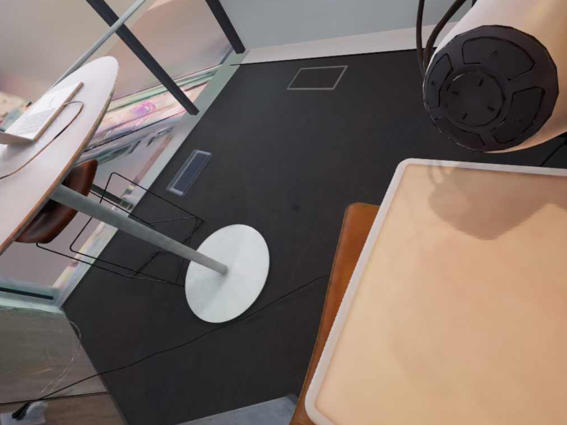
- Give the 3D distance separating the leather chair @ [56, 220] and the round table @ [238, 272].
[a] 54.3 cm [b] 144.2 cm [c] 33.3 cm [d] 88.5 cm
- [d] 88.5 cm
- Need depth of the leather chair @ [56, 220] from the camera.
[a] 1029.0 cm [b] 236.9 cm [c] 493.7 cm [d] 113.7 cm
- [d] 113.7 cm
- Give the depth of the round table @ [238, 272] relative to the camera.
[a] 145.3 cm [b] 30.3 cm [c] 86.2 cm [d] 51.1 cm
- [a] 145.3 cm
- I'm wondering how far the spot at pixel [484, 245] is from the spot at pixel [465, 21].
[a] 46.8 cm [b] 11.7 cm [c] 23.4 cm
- [c] 23.4 cm
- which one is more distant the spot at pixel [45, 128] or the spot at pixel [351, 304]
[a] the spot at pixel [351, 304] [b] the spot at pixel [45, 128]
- [b] the spot at pixel [45, 128]
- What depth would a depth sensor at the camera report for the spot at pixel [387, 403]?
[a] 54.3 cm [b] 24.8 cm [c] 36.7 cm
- [b] 24.8 cm
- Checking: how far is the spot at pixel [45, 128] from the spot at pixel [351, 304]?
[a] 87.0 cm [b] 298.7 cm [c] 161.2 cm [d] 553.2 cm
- [a] 87.0 cm
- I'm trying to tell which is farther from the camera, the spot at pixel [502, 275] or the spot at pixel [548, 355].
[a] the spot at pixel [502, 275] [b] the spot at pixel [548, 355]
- [a] the spot at pixel [502, 275]
